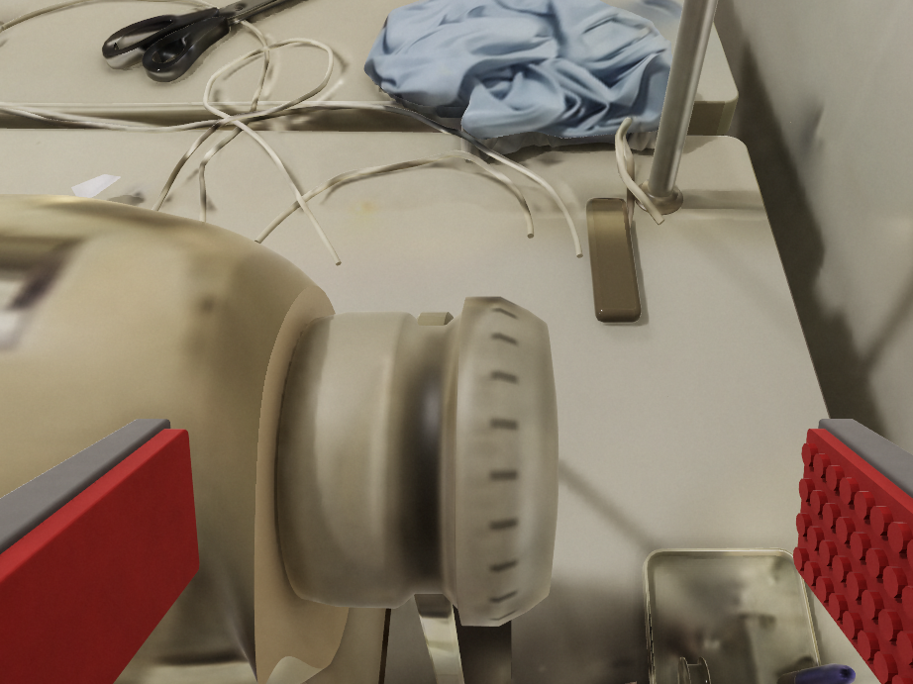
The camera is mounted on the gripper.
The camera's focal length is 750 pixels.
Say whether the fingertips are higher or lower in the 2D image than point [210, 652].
higher
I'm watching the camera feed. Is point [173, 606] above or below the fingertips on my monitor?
below
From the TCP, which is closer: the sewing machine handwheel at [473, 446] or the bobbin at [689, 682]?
the sewing machine handwheel
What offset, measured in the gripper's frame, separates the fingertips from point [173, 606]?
left 6.4 cm; down 3.9 cm; forward 2.3 cm
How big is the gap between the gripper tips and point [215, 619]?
about 7.7 cm
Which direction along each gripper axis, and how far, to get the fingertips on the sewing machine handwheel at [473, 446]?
left 0.5 cm; down 1.1 cm; forward 3.7 cm
